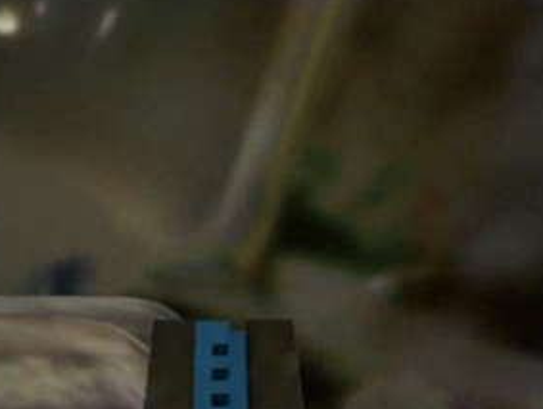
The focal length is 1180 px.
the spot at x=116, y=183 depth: 38.1 centimetres.
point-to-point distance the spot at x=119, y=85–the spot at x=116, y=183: 3.2 centimetres.
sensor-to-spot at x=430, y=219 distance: 41.8 centimetres.
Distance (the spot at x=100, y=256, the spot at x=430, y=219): 11.7 centimetres.
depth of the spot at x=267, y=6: 38.5 centimetres.
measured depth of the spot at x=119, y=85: 37.5 centimetres.
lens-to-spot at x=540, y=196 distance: 42.9 centimetres.
